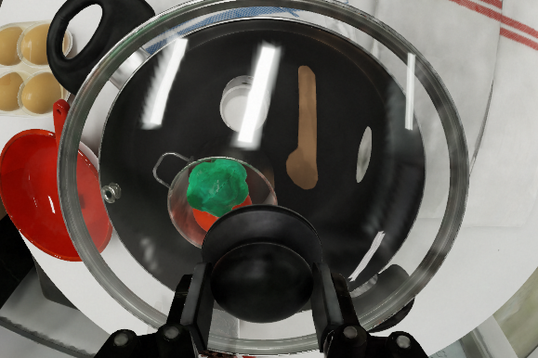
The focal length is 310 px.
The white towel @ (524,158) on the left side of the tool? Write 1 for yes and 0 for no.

0

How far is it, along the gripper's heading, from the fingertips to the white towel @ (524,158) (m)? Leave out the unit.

0.175

